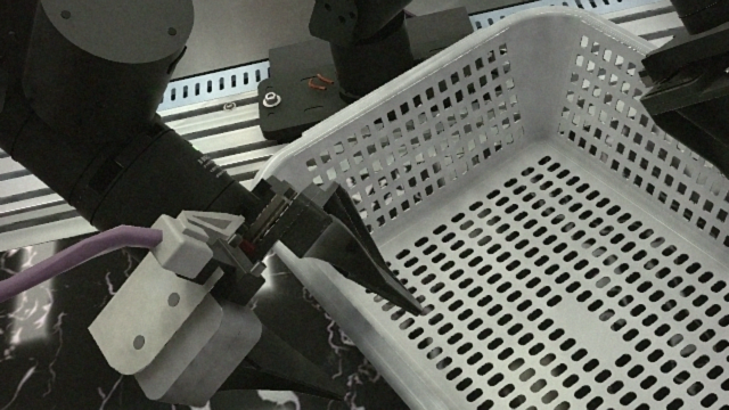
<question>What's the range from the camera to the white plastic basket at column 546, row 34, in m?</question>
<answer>~0.578 meters.</answer>
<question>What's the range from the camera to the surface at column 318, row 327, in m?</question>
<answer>~0.557 meters.</answer>
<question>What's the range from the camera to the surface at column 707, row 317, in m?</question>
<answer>~0.502 meters.</answer>
